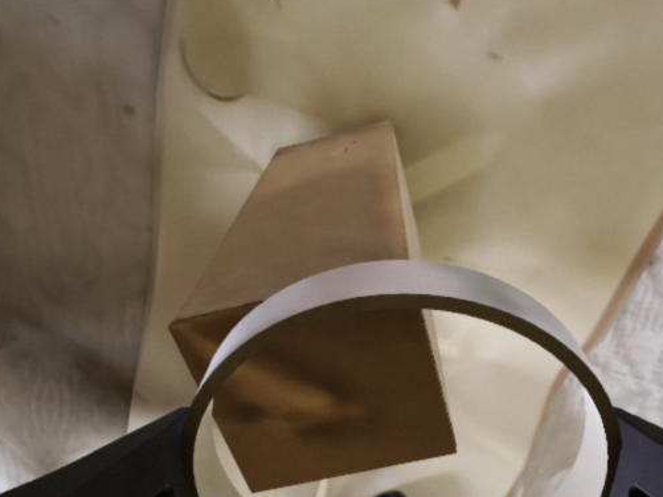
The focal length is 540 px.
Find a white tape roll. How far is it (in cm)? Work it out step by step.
Location: (597, 451)
Edge pixels: (186, 416), (616, 416)
Size in the image = 616 - 186 = 430 px
Physical size ≈ 7.4 cm
Depth = focal length * physical size / size in the image = 540 * 7.4 / 430 = 9.3 cm
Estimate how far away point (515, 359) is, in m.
0.355
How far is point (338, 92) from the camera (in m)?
0.279
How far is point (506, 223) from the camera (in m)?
0.312
